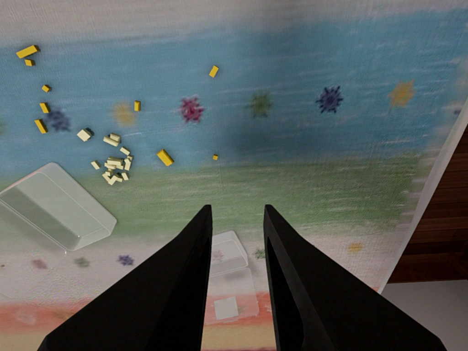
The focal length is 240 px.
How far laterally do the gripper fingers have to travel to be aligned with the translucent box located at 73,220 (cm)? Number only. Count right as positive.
-19.0
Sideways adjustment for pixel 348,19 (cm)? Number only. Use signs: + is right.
8.0
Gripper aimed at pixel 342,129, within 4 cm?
no
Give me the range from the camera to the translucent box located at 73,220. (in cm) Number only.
28.1
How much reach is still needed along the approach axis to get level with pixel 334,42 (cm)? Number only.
12.4
